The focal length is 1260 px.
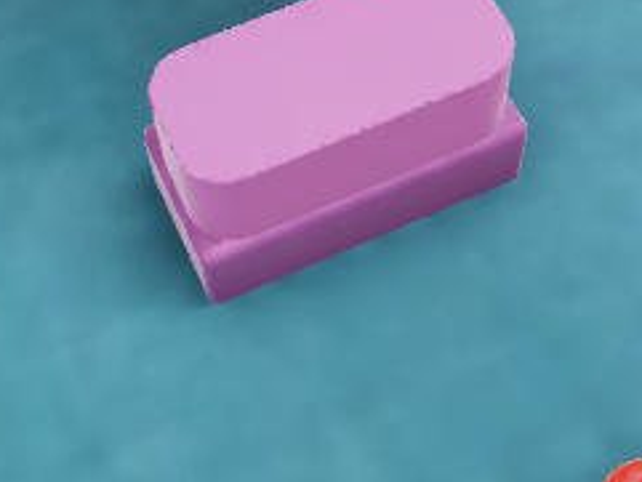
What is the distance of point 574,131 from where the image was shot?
0.831 feet

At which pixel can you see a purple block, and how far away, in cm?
(286, 110), 21.1 cm

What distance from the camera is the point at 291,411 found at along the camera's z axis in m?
0.228

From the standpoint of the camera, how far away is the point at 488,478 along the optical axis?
0.222 m

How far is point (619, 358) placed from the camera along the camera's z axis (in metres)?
0.232

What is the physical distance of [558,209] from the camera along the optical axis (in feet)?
0.805

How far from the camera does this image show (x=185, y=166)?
20.7 centimetres
